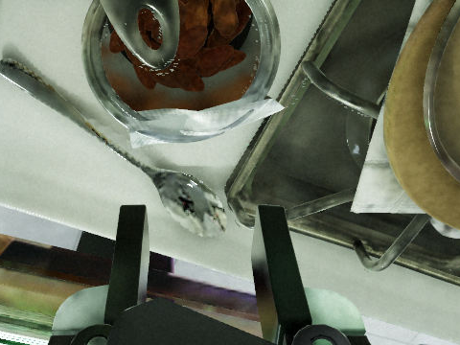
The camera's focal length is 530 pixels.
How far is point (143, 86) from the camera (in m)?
0.283
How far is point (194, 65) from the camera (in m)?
0.288
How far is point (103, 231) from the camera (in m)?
0.355
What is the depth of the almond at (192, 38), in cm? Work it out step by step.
True size ≈ 1.6 cm
Endpoints: (188, 58), (195, 26)
Size in the image = √((195 - 188)² + (58 - 26)²) = 33 px
Depth = focal length · true size / size in the image = 530 · 1.6 / 33 = 25.7 cm
